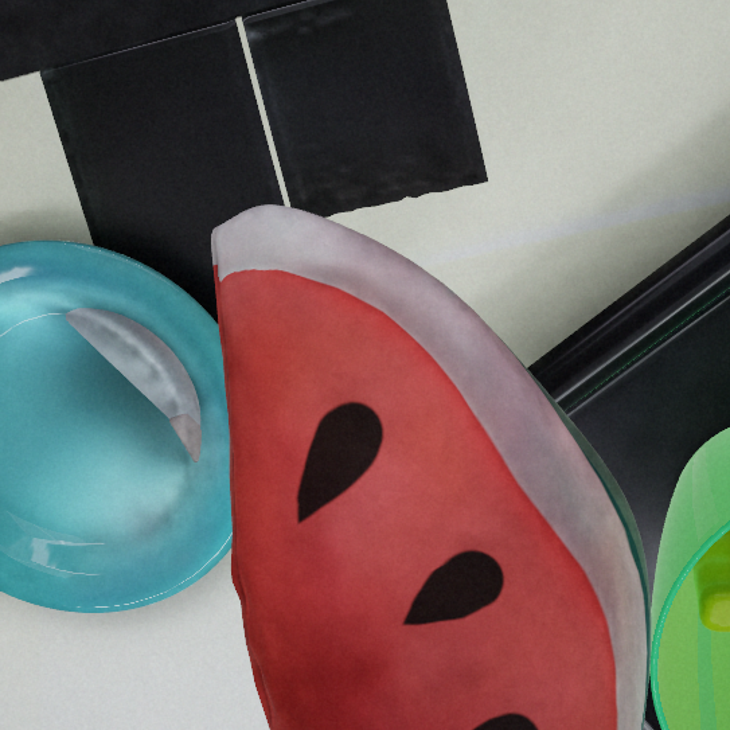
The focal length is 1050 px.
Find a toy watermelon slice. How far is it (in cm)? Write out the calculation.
Position in the image: (448, 688)
Endpoints: (231, 554), (638, 529)
Size in pixels = √((638 − 231)² + (554 − 529)²) = 408 px
Actual size ≈ 5.2 cm
Depth = focal length × actual size / size in pixels = 1050 × 5.2 / 408 = 13.4 cm
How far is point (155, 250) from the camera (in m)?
0.265
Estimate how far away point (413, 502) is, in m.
0.124
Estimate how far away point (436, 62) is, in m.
0.252
